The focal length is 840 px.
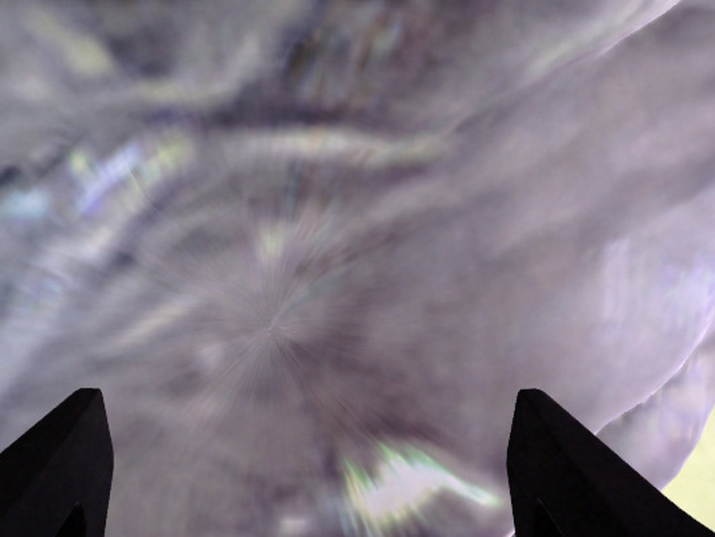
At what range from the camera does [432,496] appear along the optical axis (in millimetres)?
159

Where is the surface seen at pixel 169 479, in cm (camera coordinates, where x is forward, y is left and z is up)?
(18.4, 4.1, -4.7)

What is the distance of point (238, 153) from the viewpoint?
154 mm

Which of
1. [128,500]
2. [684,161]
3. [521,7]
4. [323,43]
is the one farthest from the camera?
[128,500]

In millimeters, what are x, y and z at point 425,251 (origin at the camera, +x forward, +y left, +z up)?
(148, -12, 3)

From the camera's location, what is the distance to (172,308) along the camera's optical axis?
174mm

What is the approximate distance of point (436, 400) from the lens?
154 mm

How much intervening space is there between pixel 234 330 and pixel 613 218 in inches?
3.13

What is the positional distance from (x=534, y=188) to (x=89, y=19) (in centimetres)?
8.3

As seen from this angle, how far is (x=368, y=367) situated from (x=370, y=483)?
0.024m

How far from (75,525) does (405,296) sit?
71 mm

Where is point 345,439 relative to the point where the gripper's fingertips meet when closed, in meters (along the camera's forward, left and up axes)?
(0.055, -0.004, -0.014)

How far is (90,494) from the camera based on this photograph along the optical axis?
0.104 m

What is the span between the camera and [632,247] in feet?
0.557

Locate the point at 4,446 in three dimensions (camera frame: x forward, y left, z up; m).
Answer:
(0.193, 0.082, -0.041)

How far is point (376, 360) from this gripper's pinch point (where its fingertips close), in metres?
0.047

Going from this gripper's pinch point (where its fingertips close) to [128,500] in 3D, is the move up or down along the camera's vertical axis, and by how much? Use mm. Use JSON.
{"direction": "down", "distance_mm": 31}

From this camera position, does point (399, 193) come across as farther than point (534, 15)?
Yes

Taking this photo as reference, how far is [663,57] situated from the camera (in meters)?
0.151

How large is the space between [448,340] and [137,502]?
83mm

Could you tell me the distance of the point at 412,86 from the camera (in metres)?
0.124

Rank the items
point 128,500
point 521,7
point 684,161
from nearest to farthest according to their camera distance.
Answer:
point 521,7
point 684,161
point 128,500

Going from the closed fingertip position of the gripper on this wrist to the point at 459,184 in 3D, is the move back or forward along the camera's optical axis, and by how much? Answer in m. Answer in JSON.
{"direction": "forward", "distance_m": 0.026}

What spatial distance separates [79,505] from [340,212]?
72 millimetres

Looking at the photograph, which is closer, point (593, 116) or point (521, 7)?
point (521, 7)

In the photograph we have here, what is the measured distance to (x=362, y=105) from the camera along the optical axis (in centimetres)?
13.2

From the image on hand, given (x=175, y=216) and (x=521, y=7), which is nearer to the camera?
(x=521, y=7)
